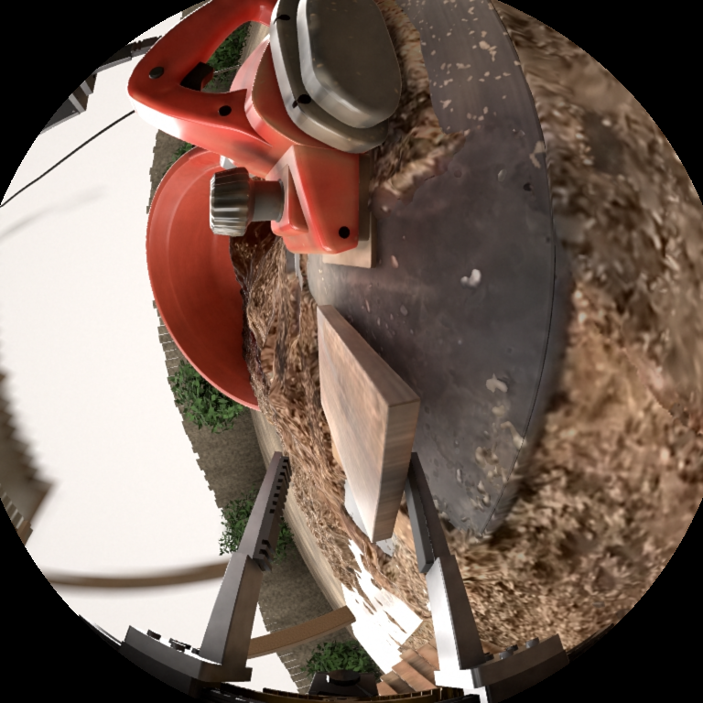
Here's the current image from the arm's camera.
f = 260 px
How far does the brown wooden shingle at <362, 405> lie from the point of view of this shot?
Its depth is about 110 mm.
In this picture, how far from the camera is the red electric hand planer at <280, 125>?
95 mm or so.
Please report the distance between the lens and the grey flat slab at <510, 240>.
Estimated at 80 mm.
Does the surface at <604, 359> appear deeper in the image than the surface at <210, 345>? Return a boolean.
False
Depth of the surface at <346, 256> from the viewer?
176 mm.
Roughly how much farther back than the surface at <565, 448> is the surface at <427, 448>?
66 mm behind.
